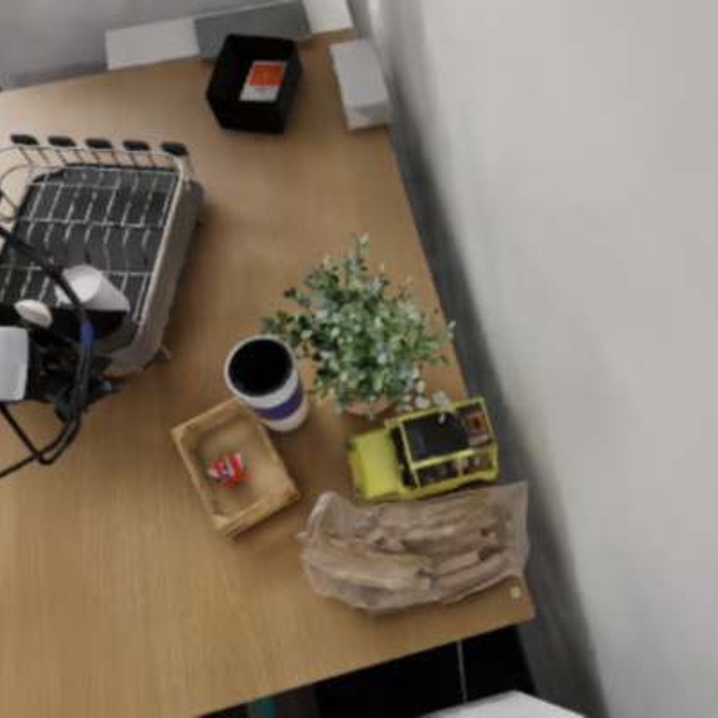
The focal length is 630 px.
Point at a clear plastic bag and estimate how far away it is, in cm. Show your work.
Location: (411, 541)
Endpoints: (300, 558), (529, 543)
Apparent size = √((529 - 300)² + (558 - 543)²) = 229 px
True size ≈ 29.4 cm
Distance = focal length × true size / apparent size = 630 × 29.4 / 229 = 80.9 cm
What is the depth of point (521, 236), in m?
0.734
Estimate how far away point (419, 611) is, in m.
0.831
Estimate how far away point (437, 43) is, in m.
0.910
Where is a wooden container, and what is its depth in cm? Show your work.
Location: (210, 435)
Endpoints: (206, 412), (261, 518)
Apparent size = √((261 - 206)² + (518 - 412)²) = 119 px
True size ≈ 16.5 cm
Distance = focal length × true size / apparent size = 630 × 16.5 / 119 = 87.4 cm
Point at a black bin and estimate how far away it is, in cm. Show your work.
Location: (232, 52)
Endpoints: (239, 130), (267, 38)
Apparent size = √((267 - 239)² + (130 - 38)²) = 96 px
True size ≈ 18.5 cm
Distance = focal length × true size / apparent size = 630 × 18.5 / 96 = 121.4 cm
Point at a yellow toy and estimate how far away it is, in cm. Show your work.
Location: (453, 447)
Endpoints: (351, 472), (495, 437)
Apparent size = √((495 - 351)² + (472 - 437)²) = 148 px
True size ≈ 19.9 cm
Distance = focal length × true size / apparent size = 630 × 19.9 / 148 = 84.7 cm
